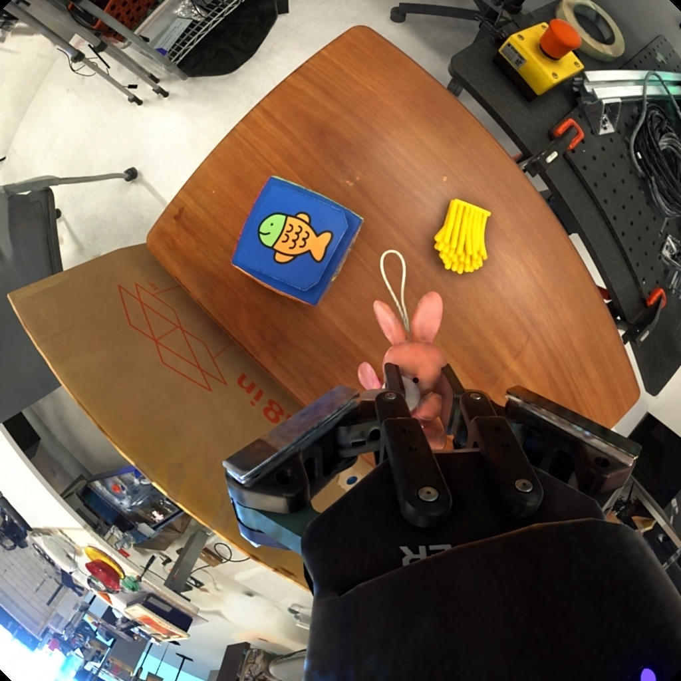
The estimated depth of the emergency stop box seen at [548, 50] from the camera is 7.6 inches.
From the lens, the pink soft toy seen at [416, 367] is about 6.1 inches away.
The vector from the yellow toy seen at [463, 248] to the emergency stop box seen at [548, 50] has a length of 10.1 inches.
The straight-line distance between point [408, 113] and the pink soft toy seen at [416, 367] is 10.0 inches.
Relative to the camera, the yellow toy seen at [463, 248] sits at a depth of 10.8 inches.
